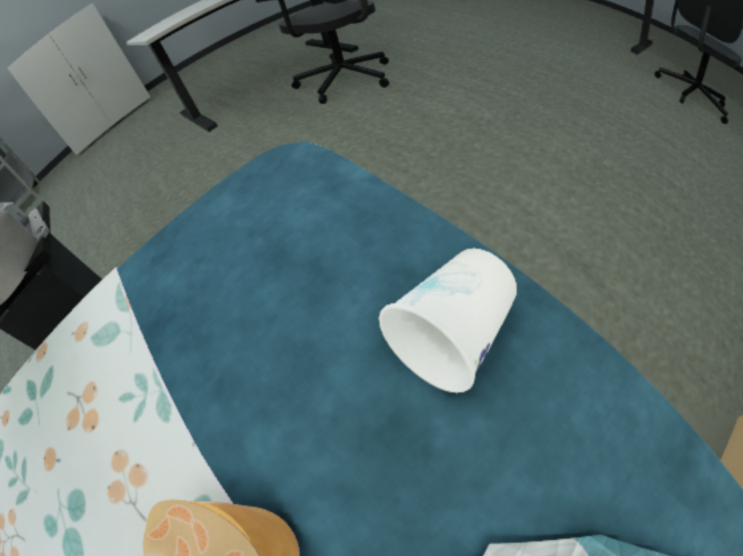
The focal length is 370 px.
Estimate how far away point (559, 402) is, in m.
0.194
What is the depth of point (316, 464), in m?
0.216
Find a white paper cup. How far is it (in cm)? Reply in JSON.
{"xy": [464, 322], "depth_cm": 17.4}
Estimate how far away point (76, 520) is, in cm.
23.1
